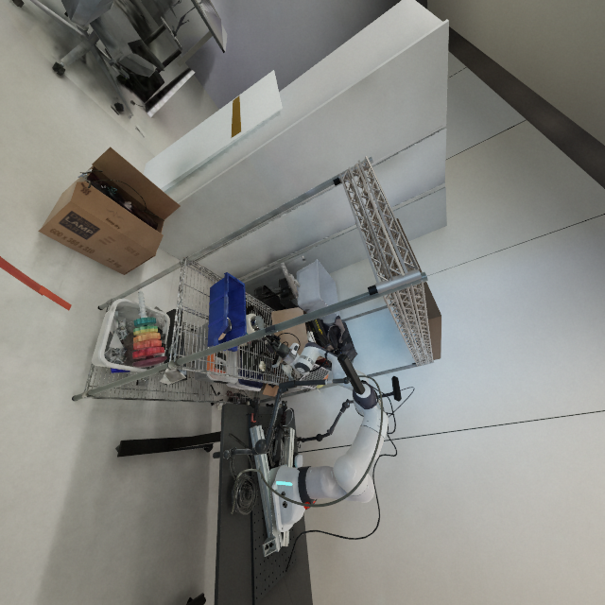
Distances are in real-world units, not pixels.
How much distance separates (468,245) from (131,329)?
243.8 centimetres

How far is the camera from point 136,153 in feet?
6.806

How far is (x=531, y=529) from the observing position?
4.217 feet

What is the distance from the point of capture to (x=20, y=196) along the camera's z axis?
4.131 feet

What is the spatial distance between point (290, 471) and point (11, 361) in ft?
4.240

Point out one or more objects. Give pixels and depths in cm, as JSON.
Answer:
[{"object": "blue plastic bin", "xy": [232, 302], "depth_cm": 127.4}]

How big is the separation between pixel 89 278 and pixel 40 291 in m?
0.241

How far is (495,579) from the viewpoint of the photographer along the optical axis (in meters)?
1.279

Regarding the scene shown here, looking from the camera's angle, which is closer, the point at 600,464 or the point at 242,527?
the point at 242,527

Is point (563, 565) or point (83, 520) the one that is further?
point (563, 565)

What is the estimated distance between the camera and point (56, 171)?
1.454 meters

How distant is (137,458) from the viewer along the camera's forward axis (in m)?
1.329

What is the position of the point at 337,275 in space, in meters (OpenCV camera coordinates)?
(0.347, -0.271, 2.438)

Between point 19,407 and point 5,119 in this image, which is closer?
point 19,407

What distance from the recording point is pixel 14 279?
113.4 centimetres

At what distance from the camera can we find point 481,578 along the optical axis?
1.303 m

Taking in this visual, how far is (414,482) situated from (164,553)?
150.1 cm

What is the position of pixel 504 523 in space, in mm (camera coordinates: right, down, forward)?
(1115, 1219, 1337)
